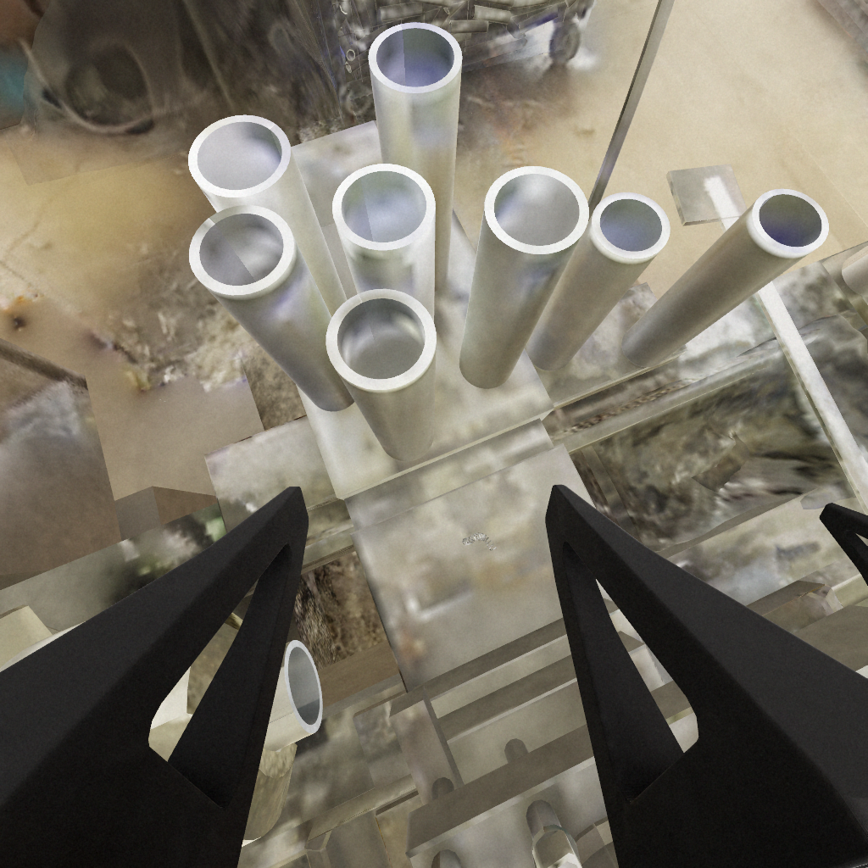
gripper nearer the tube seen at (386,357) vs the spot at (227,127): The tube seen at (386,357)
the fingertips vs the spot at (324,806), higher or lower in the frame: Higher
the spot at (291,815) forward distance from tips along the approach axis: 0.006 m
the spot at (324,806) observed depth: 0.331 m
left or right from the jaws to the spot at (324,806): Left
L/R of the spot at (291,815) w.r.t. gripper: Left
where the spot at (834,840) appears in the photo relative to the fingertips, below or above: Below
